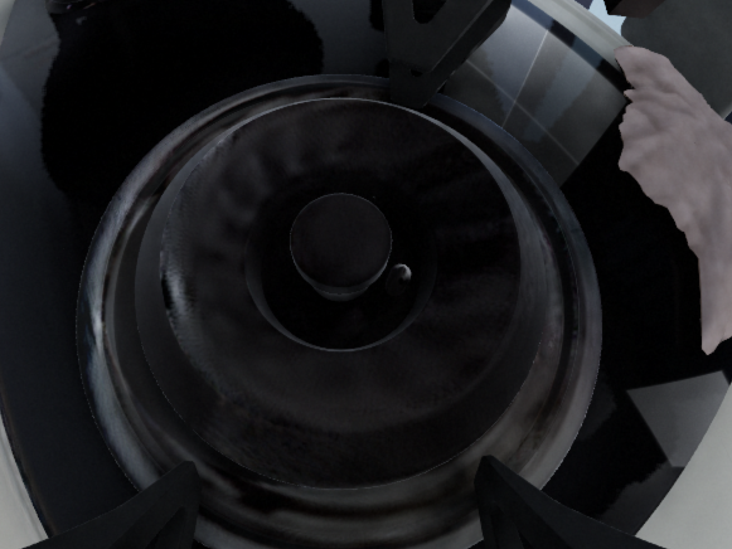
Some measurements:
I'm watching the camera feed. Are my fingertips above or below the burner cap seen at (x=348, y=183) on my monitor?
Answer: Below
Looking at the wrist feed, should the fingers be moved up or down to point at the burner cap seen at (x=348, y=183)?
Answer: Up
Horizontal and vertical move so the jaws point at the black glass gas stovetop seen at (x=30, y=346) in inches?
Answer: Left 5.2 inches, then up 0.7 inches
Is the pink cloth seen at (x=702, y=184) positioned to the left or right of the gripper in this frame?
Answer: Right
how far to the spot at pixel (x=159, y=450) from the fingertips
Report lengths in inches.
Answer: 2.4 inches
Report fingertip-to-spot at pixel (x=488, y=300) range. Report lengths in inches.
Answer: 2.8 inches
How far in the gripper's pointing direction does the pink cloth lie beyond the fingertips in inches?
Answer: 2.4 inches
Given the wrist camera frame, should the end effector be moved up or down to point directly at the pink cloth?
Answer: Up
